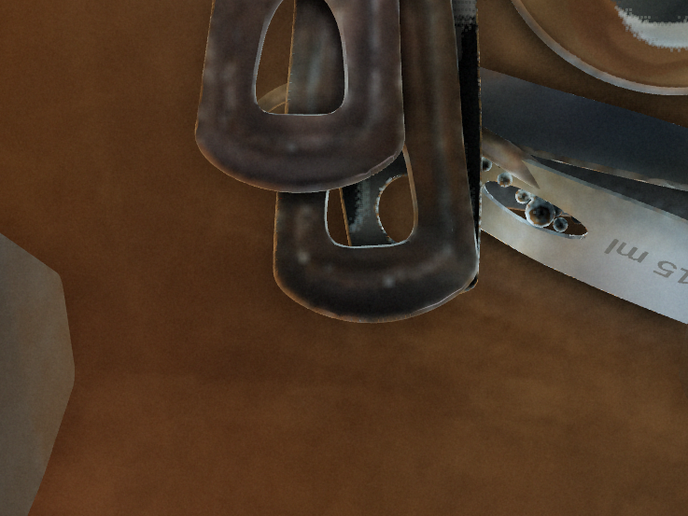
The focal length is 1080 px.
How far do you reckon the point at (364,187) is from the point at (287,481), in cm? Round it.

roughly 5 cm

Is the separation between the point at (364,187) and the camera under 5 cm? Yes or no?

No.

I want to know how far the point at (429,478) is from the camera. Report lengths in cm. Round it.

It's roughly 16 cm from the lens.

